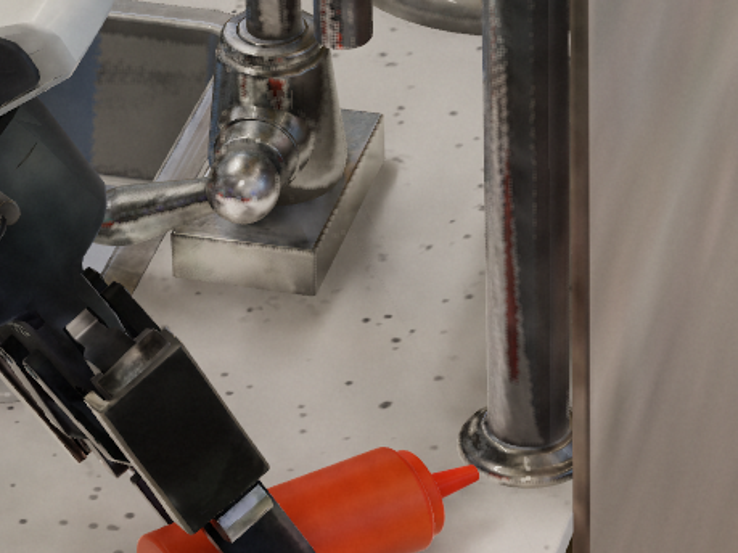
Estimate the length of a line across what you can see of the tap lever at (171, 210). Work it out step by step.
Real size ≈ 7.2 cm
Edge pixels: (104, 245), (294, 147)
Size in the image = √((294 - 104)² + (245 - 147)²) = 214 px
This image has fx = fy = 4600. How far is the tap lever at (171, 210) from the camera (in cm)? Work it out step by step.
Distance from the camera = focal length · real size / size in the image = 4600 · 7.2 / 214 = 154.8 cm
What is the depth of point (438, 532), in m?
1.423
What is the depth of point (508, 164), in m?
1.397
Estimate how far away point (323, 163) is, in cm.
155.6
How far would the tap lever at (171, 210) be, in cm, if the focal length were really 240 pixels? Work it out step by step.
Distance from the camera = focal length · real size / size in the image = 240 · 7.2 / 214 = 8.1 cm
